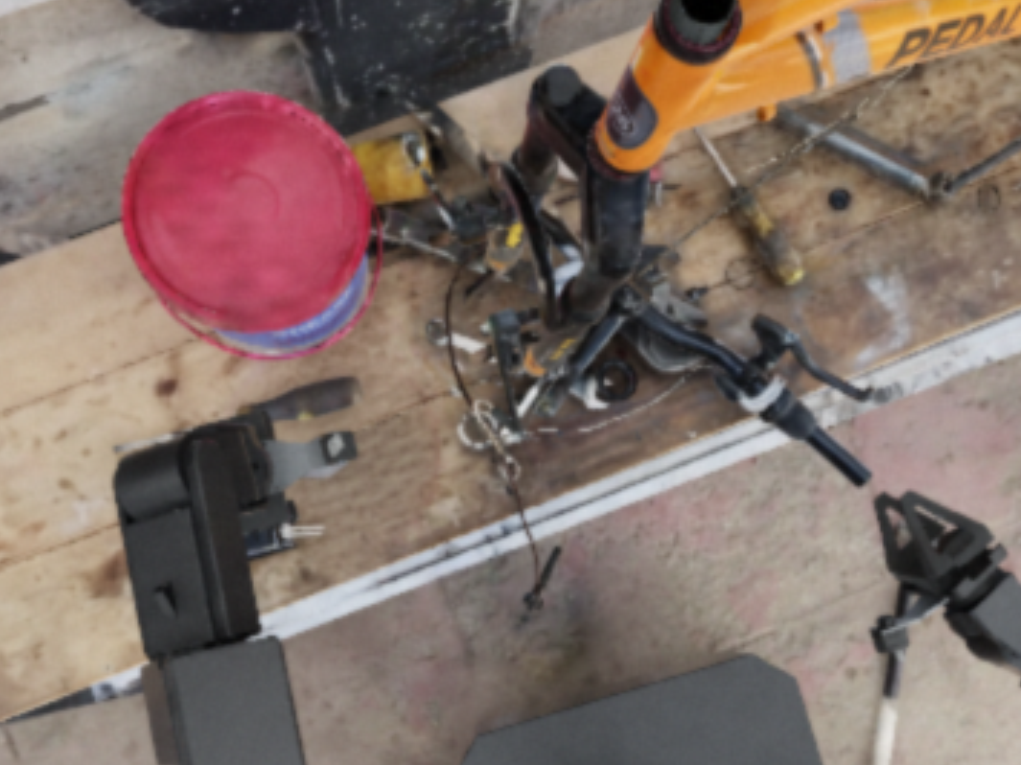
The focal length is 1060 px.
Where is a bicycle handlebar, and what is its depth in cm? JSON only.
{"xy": [783, 415], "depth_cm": 108.3}
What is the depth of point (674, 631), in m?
2.041
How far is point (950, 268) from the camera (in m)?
1.143
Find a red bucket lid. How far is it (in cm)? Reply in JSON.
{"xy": [214, 197], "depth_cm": 90.7}
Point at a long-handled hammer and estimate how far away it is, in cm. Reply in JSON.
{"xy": [881, 754], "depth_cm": 200.9}
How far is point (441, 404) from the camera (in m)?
1.105
